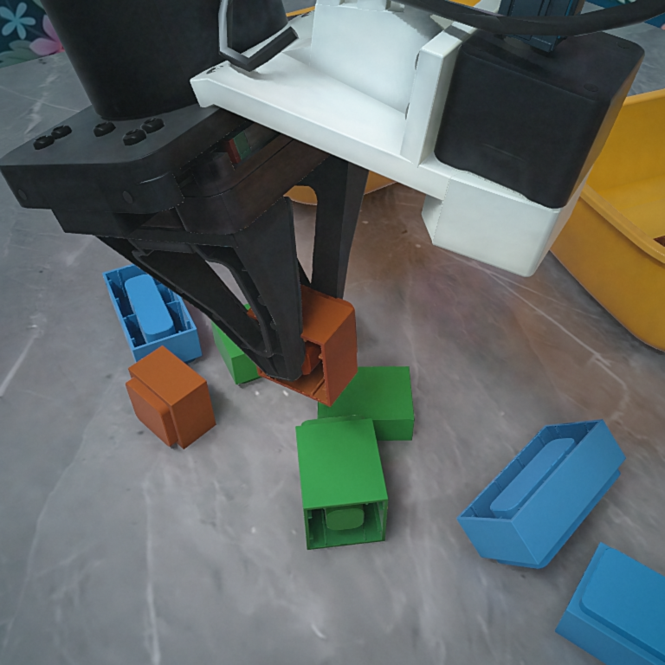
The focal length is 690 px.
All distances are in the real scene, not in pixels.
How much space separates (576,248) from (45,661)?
1.006ft

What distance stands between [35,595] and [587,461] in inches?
8.63

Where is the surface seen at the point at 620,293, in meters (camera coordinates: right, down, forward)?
(0.143, -0.019, 0.341)

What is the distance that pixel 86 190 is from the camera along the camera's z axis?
0.162 metres

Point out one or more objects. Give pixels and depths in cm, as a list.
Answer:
- blue toy brick (560,494): 25.6 cm
- orange-brown toy brick (171,416): 29.7 cm
- green toy brick (336,480): 26.2 cm

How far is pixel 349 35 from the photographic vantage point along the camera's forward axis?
15.4 cm

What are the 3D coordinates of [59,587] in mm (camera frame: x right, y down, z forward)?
(-106, 99, 267)

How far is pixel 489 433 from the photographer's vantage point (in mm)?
316

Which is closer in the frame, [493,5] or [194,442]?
[493,5]

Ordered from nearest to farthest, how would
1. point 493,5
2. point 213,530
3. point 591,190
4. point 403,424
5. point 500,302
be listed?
point 493,5, point 213,530, point 403,424, point 591,190, point 500,302

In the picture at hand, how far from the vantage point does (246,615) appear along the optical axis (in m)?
0.258

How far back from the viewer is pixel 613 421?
1.049 ft

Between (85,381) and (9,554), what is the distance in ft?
0.303

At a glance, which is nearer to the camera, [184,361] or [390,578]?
[390,578]

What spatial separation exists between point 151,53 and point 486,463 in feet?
0.719

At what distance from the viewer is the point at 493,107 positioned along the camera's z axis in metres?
0.134

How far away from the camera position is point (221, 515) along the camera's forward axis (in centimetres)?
28.8

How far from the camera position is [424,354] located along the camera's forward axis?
0.352m
